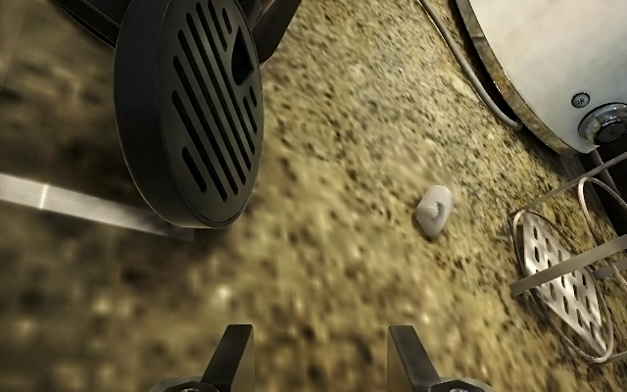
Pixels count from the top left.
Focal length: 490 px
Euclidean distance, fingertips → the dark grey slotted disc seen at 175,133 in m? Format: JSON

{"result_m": 0.078}

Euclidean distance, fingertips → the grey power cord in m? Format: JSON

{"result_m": 0.409}

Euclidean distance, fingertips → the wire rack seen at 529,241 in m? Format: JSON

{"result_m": 0.267}

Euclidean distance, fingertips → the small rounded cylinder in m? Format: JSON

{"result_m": 0.168}

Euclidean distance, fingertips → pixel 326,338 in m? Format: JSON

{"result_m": 0.069}

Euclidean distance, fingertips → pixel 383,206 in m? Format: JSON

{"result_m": 0.153}

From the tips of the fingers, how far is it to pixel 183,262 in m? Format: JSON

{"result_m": 0.069}

